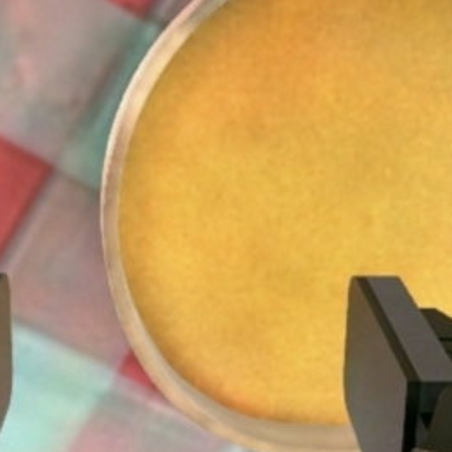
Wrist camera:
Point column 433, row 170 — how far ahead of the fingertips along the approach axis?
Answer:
~7.5 cm
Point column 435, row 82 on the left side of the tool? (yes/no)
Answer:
no
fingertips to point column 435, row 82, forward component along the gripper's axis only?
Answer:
~7.5 cm
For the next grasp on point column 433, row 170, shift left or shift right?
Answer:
right
